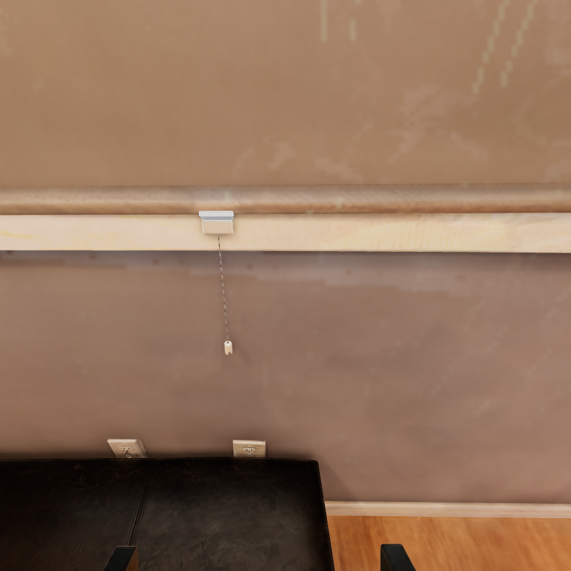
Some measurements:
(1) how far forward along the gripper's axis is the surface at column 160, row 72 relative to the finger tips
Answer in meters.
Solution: 0.186 m
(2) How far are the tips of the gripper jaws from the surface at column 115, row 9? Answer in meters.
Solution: 0.404 m
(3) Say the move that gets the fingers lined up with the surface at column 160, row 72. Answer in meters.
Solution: 0.098 m to the left, then 0.306 m up
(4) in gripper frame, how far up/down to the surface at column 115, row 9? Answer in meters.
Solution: 0.346 m up
